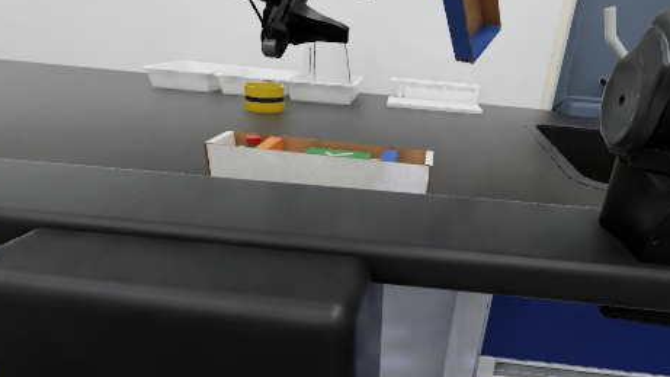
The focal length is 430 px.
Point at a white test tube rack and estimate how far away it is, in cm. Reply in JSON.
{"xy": [454, 104], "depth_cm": 114.7}
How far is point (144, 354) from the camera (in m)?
0.228
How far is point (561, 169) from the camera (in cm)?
70.8
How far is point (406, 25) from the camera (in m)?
1.168
